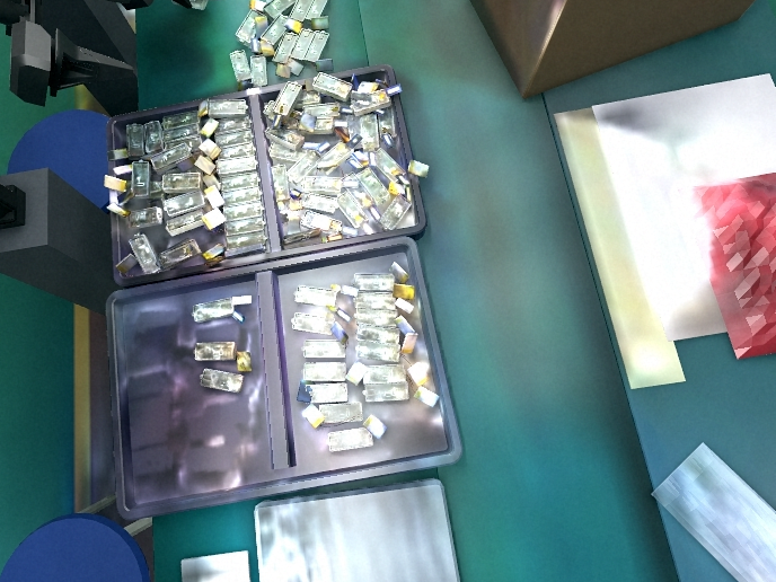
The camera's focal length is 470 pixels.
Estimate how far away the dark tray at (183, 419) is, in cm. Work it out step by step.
Real span ≈ 46.8 cm
Opposite edges: (110, 406), (440, 348)
Apparent span = √((440 − 110)² + (406 − 348)²) = 335 px
Depth = focal length × real span ÷ apparent span = 470 × 46.8 ÷ 335 = 65.7 cm
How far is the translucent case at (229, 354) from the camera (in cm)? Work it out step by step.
Real span ≈ 8.4 cm
Opposite edges: (196, 346), (251, 360)
Apparent span = √((251 − 196)² + (360 − 346)²) = 57 px
Depth = focal length × real span ÷ apparent span = 470 × 8.4 ÷ 57 = 69.3 cm
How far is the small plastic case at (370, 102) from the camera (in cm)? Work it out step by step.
Real span ≈ 6.8 cm
Opposite edges: (355, 115), (390, 86)
Apparent span = √((390 − 355)² + (115 − 86)²) = 45 px
Depth = focal length × real span ÷ apparent span = 470 × 6.8 ÷ 45 = 71.0 cm
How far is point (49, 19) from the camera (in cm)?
103.9
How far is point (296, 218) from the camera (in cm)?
71.3
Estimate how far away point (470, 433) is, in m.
0.65
